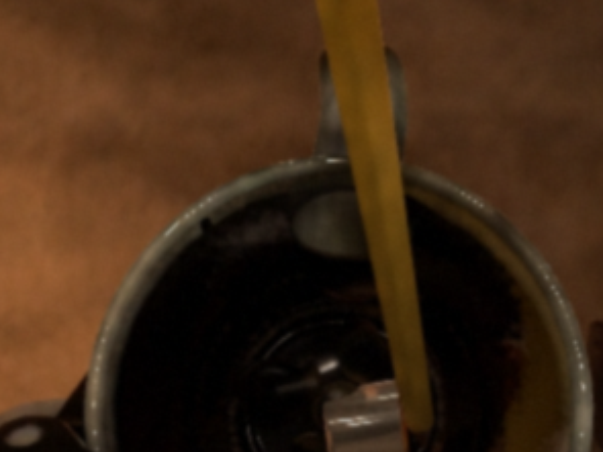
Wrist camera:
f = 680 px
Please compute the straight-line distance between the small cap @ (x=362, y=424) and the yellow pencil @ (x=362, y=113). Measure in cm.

9.1 centimeters

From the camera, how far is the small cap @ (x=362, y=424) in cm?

15.6 centimeters

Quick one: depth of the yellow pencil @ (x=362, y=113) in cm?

8.8 centimeters

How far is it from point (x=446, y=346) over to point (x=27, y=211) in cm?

12.5 centimeters

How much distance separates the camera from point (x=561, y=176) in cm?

19.3 centimeters

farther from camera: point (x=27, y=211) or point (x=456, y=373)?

point (x=27, y=211)

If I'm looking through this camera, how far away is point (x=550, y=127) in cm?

19.4 centimeters

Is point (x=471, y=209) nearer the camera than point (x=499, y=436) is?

yes

